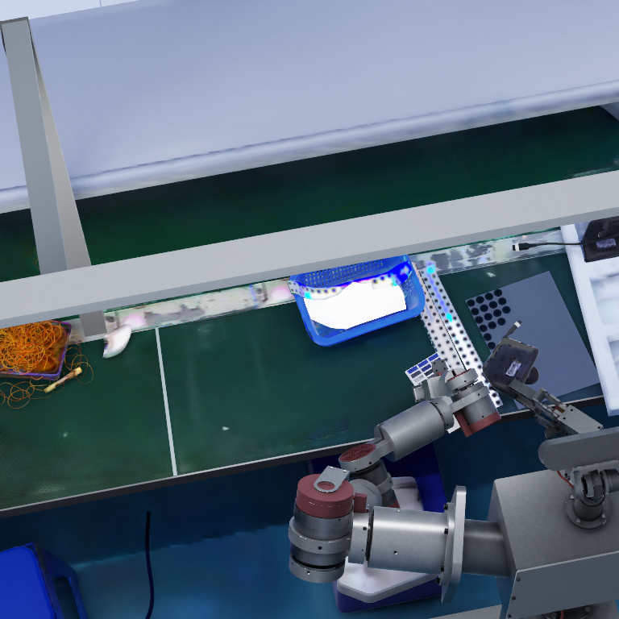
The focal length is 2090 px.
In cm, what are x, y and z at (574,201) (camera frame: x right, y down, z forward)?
(39.4, -16.2, 311.5)

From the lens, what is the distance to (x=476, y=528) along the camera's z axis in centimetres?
344.4

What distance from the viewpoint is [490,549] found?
3.429 metres

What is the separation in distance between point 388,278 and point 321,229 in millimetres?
1213

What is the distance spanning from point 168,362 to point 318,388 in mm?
314

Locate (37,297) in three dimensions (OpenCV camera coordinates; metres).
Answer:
(-0.399, -0.018, 3.063)

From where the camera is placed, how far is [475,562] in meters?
3.433

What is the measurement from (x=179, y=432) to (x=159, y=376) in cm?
13.0

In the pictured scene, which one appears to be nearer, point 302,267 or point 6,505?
point 302,267

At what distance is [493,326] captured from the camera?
14.074 ft

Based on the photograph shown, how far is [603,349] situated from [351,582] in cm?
72.6

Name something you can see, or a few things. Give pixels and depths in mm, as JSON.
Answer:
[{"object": "curved dotted strip", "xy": [400, 273], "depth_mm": 4273}, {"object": "thin dark rod", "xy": [146, 547], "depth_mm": 4672}, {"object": "white sheet", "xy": [375, 305], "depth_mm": 4302}]

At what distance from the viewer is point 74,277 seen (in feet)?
10.091

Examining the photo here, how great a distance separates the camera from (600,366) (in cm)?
418.7

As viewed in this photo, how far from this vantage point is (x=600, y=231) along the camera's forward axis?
14.179 feet

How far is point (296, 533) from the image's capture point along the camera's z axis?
3435mm

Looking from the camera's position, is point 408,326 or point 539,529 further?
point 408,326

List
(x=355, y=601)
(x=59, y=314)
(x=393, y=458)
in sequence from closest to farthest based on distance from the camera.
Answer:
(x=59, y=314) → (x=393, y=458) → (x=355, y=601)
